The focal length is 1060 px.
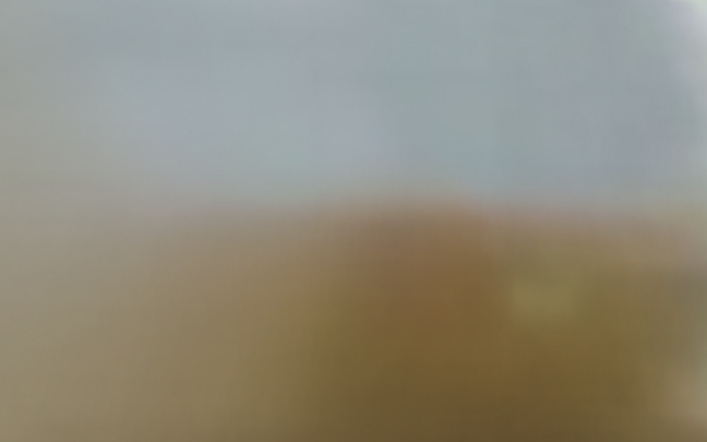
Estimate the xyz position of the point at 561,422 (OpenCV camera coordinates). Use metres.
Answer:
(0.022, 0.021, 0.109)

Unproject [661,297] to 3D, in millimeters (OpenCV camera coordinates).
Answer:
(34, 9, 118)

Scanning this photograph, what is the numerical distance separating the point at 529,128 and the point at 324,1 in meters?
0.033

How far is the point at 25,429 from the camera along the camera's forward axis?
0.356 feet

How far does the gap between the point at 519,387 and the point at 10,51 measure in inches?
3.02

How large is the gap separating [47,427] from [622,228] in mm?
67

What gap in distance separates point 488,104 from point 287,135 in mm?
25

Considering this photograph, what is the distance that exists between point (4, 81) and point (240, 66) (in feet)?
0.096

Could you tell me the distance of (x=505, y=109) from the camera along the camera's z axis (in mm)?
133

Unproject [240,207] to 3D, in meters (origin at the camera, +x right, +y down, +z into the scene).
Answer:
(-0.013, -0.001, 0.124)

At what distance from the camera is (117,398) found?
0.110 meters

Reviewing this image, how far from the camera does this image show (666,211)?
4.90 inches

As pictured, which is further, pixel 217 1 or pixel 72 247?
pixel 217 1

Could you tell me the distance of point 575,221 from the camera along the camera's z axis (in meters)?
0.123

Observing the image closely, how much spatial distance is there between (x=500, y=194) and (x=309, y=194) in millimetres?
22

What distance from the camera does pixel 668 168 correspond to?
12.8cm

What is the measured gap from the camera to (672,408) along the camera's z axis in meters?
0.110

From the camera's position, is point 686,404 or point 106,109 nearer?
point 686,404

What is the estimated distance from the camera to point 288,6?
14.2 cm

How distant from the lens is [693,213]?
124mm
